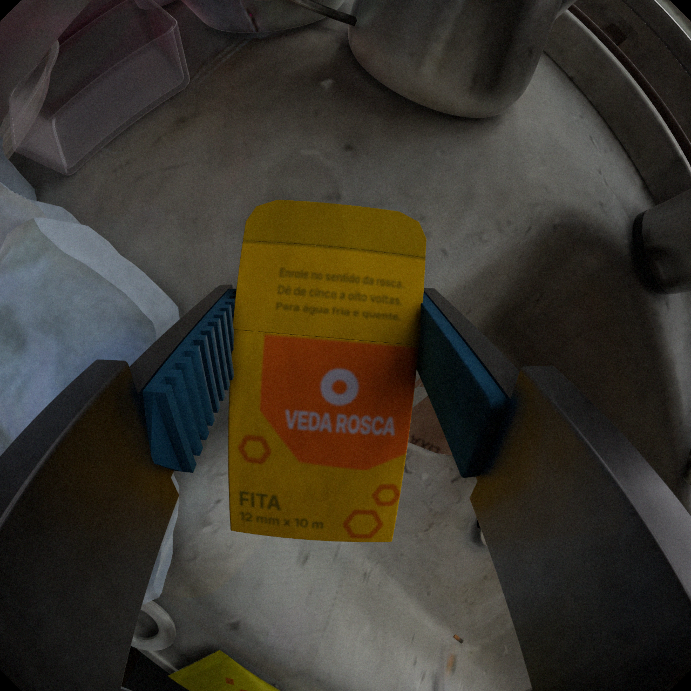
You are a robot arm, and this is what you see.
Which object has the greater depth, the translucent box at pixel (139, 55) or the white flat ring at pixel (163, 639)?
white flat ring
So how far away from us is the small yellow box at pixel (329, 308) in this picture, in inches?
2.9
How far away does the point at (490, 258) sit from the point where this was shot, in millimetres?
153
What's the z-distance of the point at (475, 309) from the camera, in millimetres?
206
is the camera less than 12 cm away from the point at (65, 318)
yep
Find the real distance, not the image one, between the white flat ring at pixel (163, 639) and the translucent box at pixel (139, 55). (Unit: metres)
0.313
